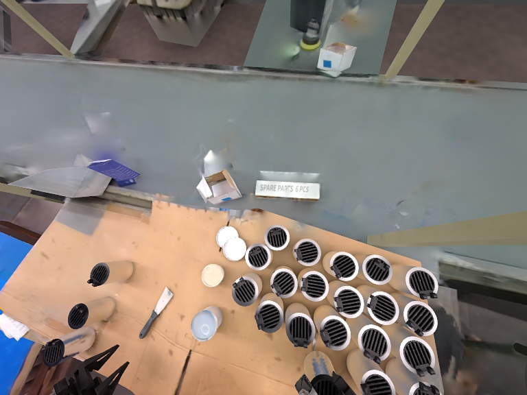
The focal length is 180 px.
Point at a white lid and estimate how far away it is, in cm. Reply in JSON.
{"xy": [236, 245], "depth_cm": 69.2}
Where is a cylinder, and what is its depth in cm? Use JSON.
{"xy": [310, 249], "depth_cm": 57.1}
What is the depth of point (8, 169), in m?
1.038
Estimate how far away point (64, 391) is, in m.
0.445
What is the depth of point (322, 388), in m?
0.435
